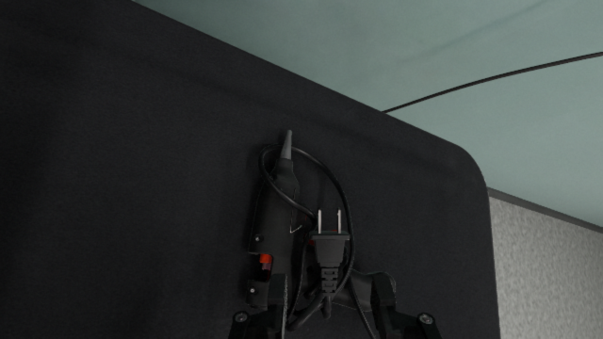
**Question:** Tell me the along-axis distance from the gripper's tips to the surface at [13, 189].
**Answer:** 19 millimeters.

**Question:** Tell me the along-axis distance from the gripper's tips to the surface at [165, 33].
A: 113 millimeters
B: 699 millimeters
C: 207 millimeters
D: 381 millimeters
**Answer:** A: 113 millimeters

**Question:** Tell me the along-axis distance from the gripper's tips to the surface at [446, 185].
A: 410 millimeters
B: 107 millimeters
C: 209 millimeters
D: 55 millimeters
**Answer:** C: 209 millimeters

**Question:** How much up or down, in gripper terms, separates the jaws' aim from the surface at [165, 33]?
A: 123 millimeters down
B: 123 millimeters up
**Answer:** B: 123 millimeters up

**Question:** What side-to-side motion aligns the claw with the surface at [13, 189]?
A: 162 millimeters to the left
B: 162 millimeters to the right
**Answer:** A: 162 millimeters to the left

**Question:** To center the gripper on the surface at [165, 33], go left or right?
A: right
B: left
**Answer:** B: left

